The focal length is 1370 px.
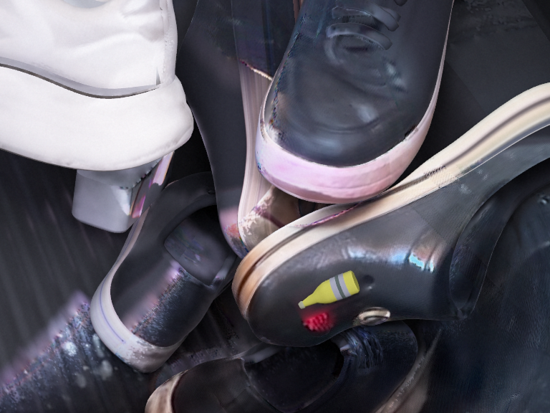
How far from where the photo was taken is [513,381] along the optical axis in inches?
31.53

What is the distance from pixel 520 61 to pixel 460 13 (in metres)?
0.054

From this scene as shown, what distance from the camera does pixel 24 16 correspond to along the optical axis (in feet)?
2.279

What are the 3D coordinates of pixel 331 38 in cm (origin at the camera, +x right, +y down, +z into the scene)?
(3.3, -9.8, 80.2)

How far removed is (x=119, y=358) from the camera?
858mm

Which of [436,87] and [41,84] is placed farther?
[436,87]

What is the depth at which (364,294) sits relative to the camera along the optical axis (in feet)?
2.624

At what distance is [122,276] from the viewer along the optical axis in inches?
33.68

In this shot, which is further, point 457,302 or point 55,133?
point 457,302

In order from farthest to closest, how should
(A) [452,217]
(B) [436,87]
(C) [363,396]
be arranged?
(C) [363,396] → (B) [436,87] → (A) [452,217]

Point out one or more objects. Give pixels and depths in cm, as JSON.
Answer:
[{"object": "black sneaker", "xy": [329, 127], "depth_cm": 77.5}, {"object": "black clog", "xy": [350, 250], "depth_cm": 79.9}]

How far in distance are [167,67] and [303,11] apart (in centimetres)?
15.0

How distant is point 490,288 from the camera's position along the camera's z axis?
870mm

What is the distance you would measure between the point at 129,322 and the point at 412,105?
21.8 cm

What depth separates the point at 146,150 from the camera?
695 mm

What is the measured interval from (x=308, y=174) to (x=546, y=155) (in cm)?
13.3

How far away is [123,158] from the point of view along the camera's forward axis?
2.272 feet

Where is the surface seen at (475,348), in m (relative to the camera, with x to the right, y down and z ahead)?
(0.130, 0.092, 0.893)
